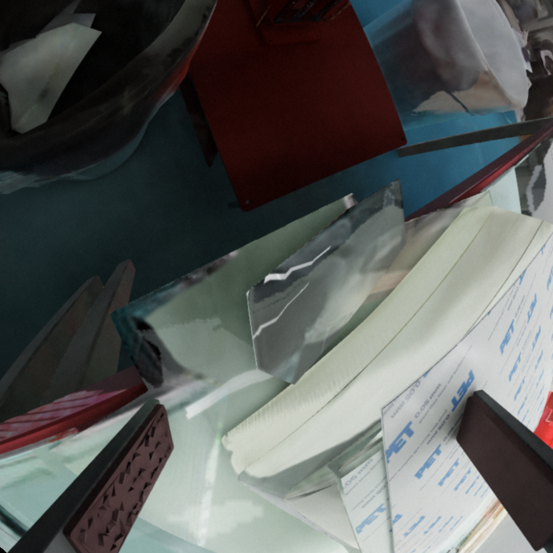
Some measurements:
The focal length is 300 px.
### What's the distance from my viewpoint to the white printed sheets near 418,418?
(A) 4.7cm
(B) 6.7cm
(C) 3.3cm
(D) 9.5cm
(B) 6.7cm

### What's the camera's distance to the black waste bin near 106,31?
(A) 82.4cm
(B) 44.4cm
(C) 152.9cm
(B) 44.4cm

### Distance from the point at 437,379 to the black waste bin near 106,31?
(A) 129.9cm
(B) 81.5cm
(B) 81.5cm

